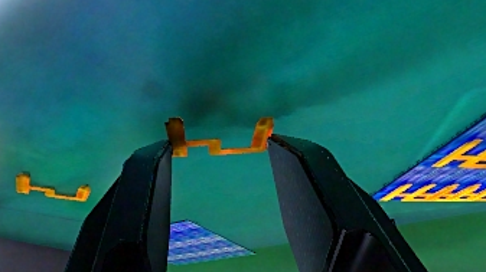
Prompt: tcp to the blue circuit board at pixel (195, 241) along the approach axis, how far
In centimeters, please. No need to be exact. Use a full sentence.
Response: The axial distance from the jaws to the blue circuit board at pixel (195, 241) is 8 centimeters.

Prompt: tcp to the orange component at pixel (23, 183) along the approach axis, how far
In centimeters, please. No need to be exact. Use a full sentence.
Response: The axial distance from the jaws to the orange component at pixel (23, 183) is 3 centimeters.

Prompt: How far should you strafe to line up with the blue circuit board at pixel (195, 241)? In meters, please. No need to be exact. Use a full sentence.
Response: In the left-right direction, the blue circuit board at pixel (195, 241) is displaced from the claw by 0.01 meters to the left.

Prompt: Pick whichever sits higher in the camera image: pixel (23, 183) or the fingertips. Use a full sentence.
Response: In the camera image, the fingertips appear higher than pixel (23, 183).

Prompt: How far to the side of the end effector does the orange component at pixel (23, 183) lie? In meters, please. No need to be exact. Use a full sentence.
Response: To line the gripper up with the orange component at pixel (23, 183), it needs to move 0.09 meters to the left.

